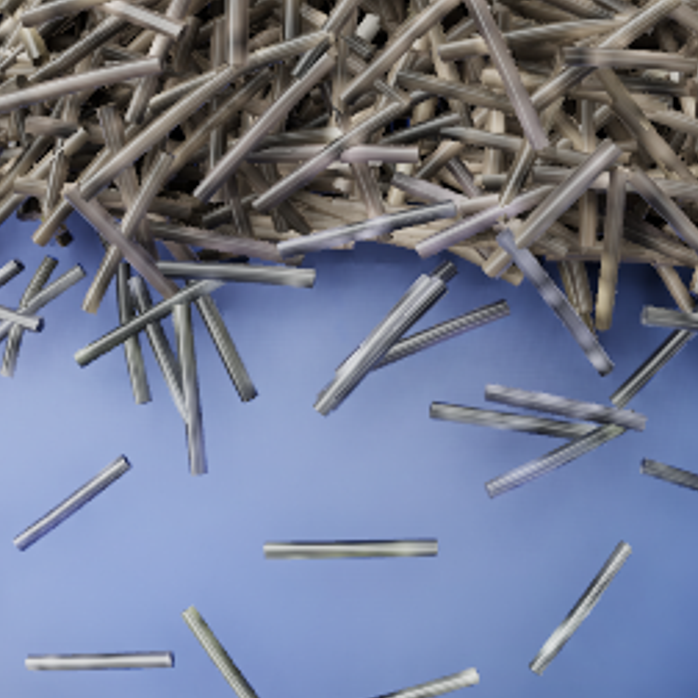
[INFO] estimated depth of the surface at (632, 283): 98mm.
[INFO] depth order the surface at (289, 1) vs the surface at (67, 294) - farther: The surface at (67, 294).
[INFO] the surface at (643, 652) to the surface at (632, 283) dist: 56mm.
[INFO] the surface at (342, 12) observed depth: 74mm.
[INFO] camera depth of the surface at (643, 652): 86mm.
